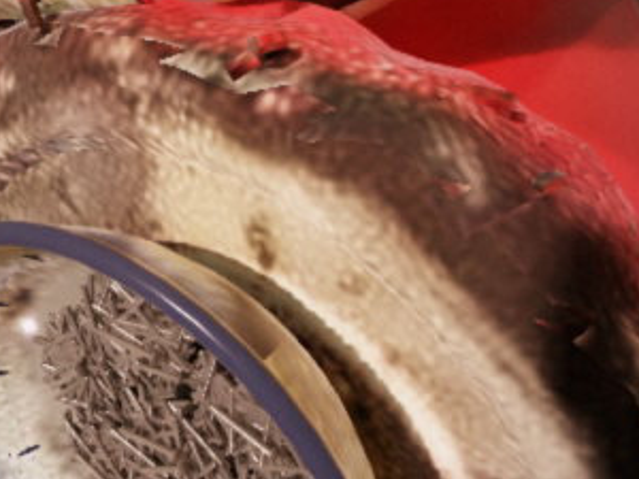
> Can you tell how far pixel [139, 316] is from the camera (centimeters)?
Looks like 10.9 cm.
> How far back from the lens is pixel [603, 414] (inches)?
Roughly 3.4 in.
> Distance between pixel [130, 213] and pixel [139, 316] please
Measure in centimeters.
The distance is about 2.3 cm.
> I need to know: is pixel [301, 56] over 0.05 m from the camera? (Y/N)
Y
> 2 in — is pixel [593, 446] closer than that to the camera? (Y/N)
N
